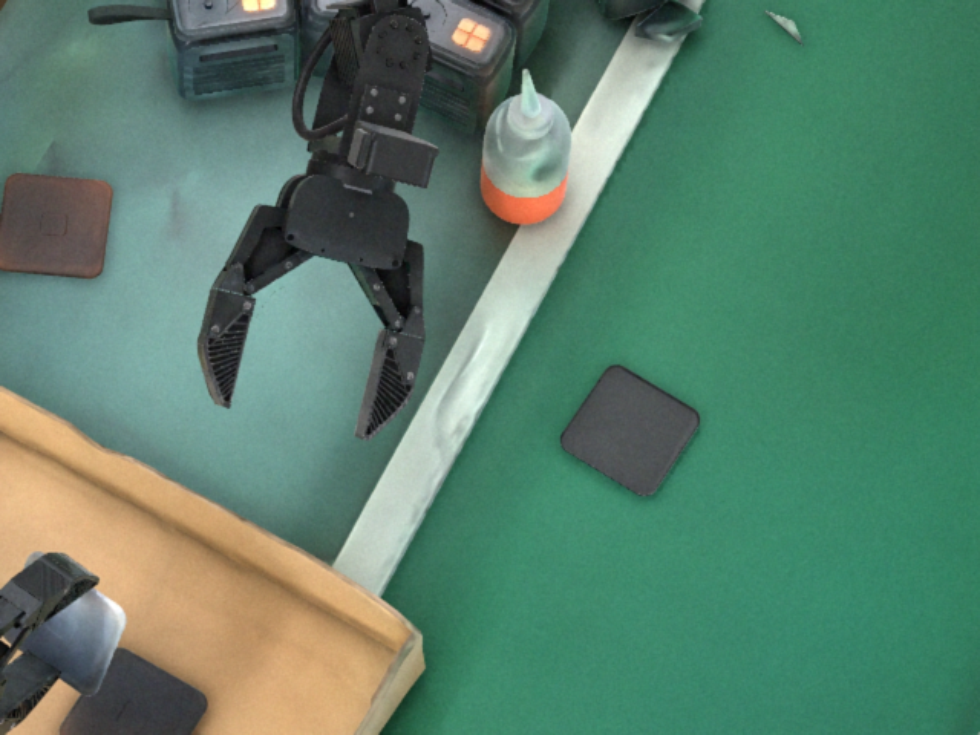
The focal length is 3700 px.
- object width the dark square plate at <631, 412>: 0.07 meters
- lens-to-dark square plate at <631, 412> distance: 2.51 meters
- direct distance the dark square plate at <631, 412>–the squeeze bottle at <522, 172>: 0.18 meters
